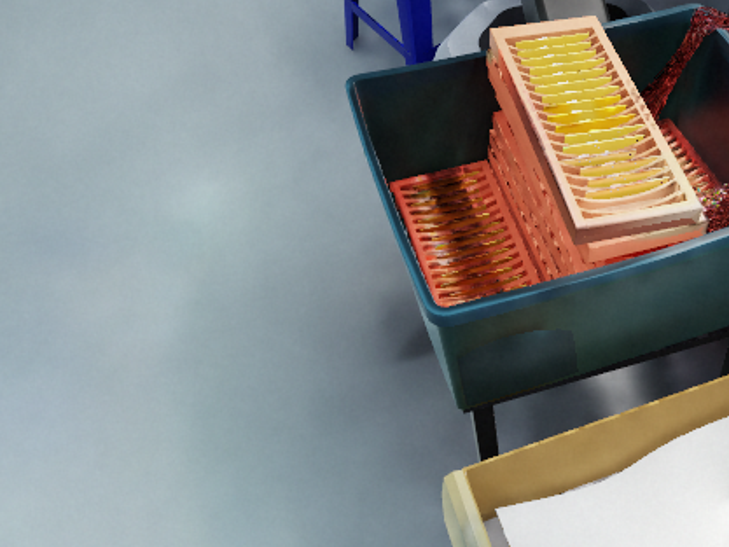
Depth of the white sheet near (707, 484) from the viewer? 1.09 meters
The point at (623, 399) is how far from the camera? 1.49 meters
between the dark plastic bin near (422, 131) and the point at (166, 331) which is further from camera the point at (166, 331)
In this picture, how far from the camera is the point at (534, 374)? 1.08 meters
Check: the point at (609, 511) nearer than 0.6 meters to camera? no
distance camera the point at (172, 289) 1.84 meters
Is the point at (546, 261) farther from the camera than the point at (369, 256), or is it the other way around? the point at (369, 256)
How much is the distance from the dark plastic bin near (422, 131) to the white sheet near (707, 484)? 0.64 meters
